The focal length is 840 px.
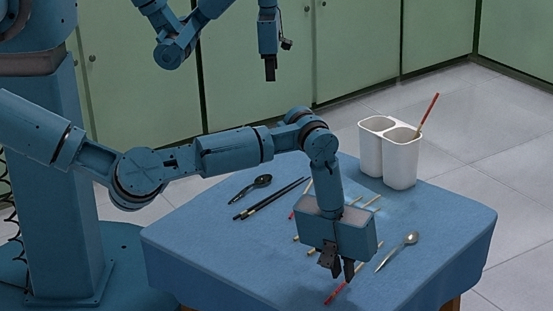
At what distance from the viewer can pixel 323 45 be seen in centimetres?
328.3

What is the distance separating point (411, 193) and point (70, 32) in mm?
807

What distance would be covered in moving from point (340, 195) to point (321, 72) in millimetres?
1939

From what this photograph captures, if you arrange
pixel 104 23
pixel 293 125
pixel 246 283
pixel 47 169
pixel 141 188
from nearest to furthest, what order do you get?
1. pixel 141 188
2. pixel 293 125
3. pixel 246 283
4. pixel 47 169
5. pixel 104 23

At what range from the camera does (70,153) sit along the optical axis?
131.3 centimetres

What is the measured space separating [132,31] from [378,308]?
1626 mm

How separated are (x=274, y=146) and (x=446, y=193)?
0.611 metres

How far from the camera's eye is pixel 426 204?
182.7cm

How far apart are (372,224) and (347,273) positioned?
5.42 inches

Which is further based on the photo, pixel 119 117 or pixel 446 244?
pixel 119 117

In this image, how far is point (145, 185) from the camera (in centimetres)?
129.3

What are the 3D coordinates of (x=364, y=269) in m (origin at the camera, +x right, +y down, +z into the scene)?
(0.169, 0.219, 1.624)

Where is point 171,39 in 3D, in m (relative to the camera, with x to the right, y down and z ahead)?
(-0.256, -0.284, 2.048)

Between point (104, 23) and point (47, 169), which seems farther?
point (104, 23)

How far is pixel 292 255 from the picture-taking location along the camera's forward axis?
167.5cm

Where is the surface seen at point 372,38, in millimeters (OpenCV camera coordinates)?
(387, -470, 3411)

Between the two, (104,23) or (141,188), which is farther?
(104,23)

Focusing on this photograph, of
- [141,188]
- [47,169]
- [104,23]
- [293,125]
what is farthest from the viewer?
[104,23]

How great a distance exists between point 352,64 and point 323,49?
0.560 feet

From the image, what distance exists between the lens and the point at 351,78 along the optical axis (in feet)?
11.259

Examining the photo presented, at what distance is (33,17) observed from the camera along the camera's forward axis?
153.4 cm

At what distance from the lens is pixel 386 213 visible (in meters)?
1.801

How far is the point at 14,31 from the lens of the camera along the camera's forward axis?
149.0 centimetres
